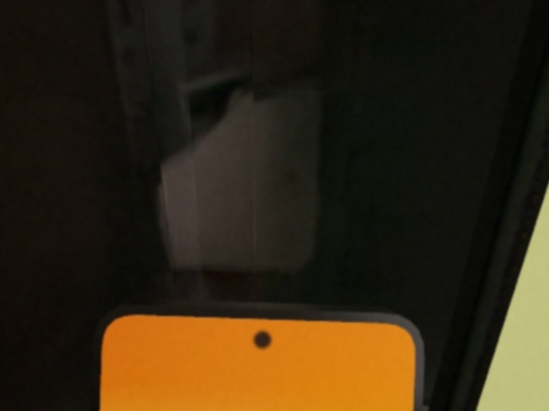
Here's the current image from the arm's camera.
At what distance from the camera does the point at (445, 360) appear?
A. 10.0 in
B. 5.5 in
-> B.
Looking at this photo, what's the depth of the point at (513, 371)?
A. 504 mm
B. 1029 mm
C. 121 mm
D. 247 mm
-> C.
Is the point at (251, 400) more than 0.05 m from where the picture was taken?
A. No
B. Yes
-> B.
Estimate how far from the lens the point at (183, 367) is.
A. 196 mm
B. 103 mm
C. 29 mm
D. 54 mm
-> B.
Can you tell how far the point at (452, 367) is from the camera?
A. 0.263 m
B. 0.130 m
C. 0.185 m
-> B.
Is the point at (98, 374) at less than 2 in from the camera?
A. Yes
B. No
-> B.
